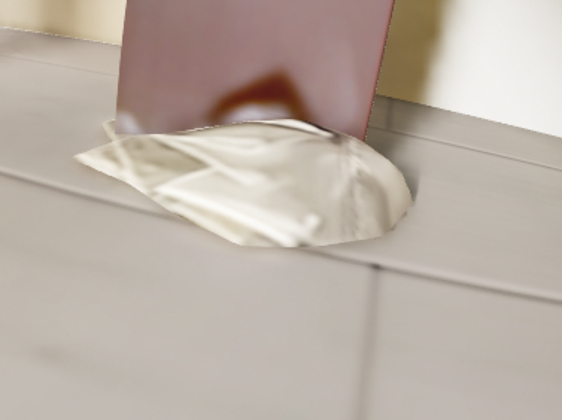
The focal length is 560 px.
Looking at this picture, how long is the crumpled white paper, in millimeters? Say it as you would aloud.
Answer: One hundred five millimetres
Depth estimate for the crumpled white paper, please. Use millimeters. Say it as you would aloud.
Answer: One hundred eighty-nine millimetres
